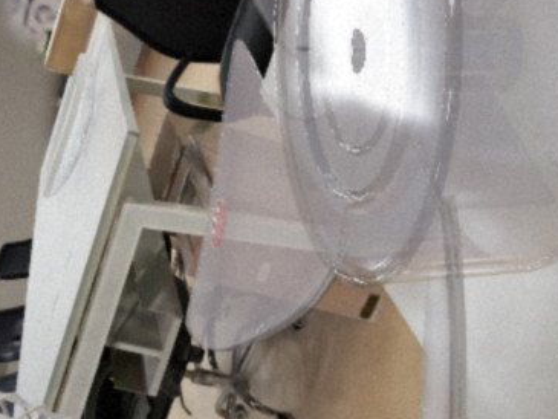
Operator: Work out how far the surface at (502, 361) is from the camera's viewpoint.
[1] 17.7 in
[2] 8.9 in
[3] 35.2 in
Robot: 1
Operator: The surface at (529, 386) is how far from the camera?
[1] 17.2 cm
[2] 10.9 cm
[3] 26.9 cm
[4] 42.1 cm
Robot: 4
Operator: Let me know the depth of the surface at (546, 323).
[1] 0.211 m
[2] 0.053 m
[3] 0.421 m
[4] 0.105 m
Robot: 3
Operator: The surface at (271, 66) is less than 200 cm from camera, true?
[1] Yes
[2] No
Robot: 1
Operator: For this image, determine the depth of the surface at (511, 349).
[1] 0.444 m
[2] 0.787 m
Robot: 1
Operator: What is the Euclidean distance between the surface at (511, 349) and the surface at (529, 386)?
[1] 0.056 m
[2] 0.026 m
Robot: 2
